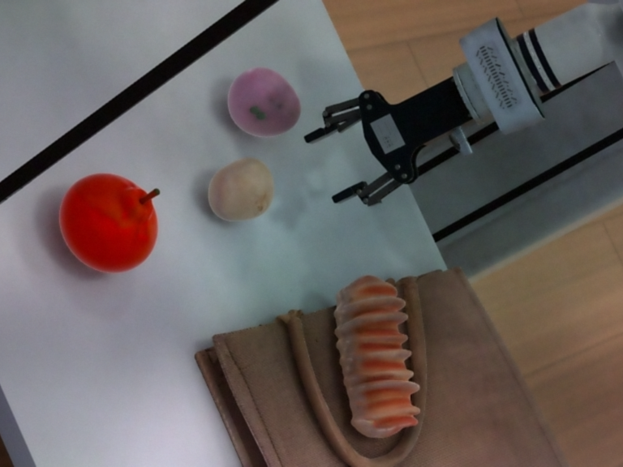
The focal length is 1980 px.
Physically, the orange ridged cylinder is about 0.15 m in length.
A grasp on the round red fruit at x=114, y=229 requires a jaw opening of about 0.08 m.
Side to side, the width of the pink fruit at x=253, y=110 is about 0.07 m.
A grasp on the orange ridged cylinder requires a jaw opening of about 0.06 m.
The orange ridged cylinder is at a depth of 1.77 m.
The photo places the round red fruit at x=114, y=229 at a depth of 1.61 m.
